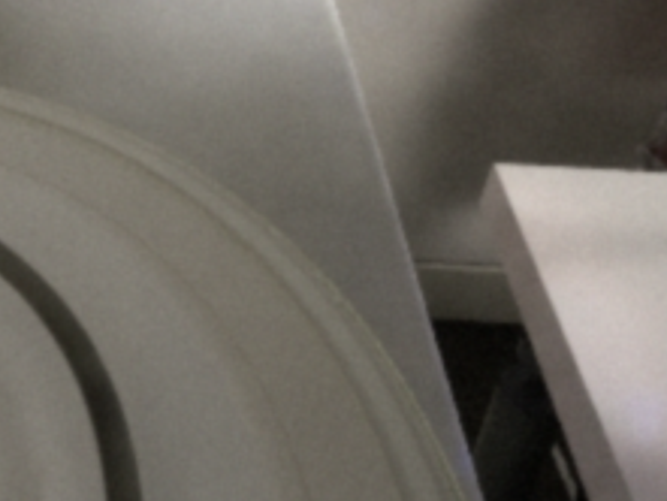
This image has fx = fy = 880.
[request] point [641, 37] vs point [553, 312], which is further away
[reply] point [641, 37]
[request] How far do you reckon point [665, 402] is from point [297, 212] (inches)? Roughly is fine.
[reply] 9
[request] Along the viewing direction, how far away is point [460, 463] (inches)? Roughly is fine.
[reply] 6
